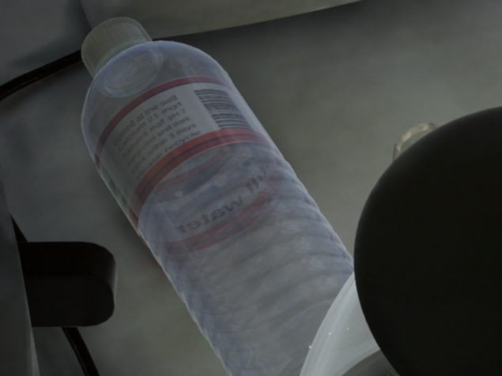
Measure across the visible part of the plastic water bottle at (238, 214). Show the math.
Actual size ≈ 6.1 cm
Opposite edges: (159, 264), (297, 177)
Size in pixels = sqrt((297 - 159)^2 + (264 - 177)^2) = 163 px
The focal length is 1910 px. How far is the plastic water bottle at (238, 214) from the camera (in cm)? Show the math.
Distance from the camera = focal length * actual size / size in pixels = 1910 * 6.1 / 163 = 71.5 cm
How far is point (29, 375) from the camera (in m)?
0.568
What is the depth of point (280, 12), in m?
0.805
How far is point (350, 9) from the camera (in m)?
0.844
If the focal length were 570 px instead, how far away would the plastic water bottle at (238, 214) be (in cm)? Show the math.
Distance from the camera = focal length * actual size / size in pixels = 570 * 6.1 / 163 = 21.3 cm
